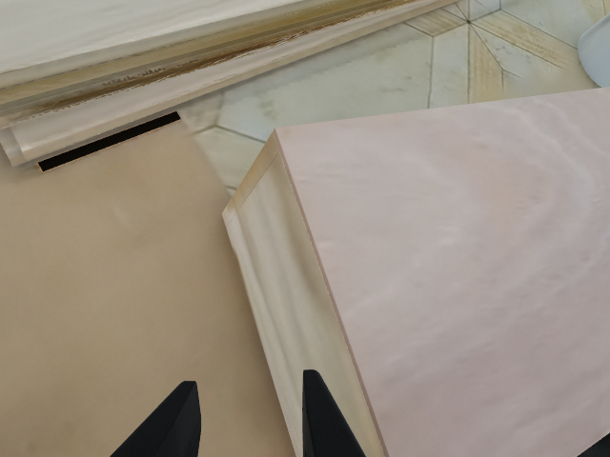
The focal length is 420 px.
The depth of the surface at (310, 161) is 17 centimetres.
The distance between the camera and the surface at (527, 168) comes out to 21 centimetres.
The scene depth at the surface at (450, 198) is 19 centimetres.
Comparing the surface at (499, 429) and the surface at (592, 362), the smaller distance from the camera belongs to the surface at (499, 429).
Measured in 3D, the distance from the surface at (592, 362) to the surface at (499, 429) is 6 centimetres.
